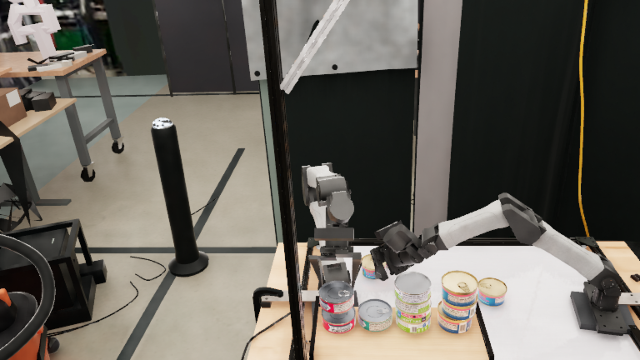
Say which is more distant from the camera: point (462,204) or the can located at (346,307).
point (462,204)
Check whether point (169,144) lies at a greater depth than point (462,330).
yes
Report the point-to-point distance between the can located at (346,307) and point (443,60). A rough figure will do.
~1.5 metres
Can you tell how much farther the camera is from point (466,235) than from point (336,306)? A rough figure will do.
~0.2 metres
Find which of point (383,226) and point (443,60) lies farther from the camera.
point (383,226)
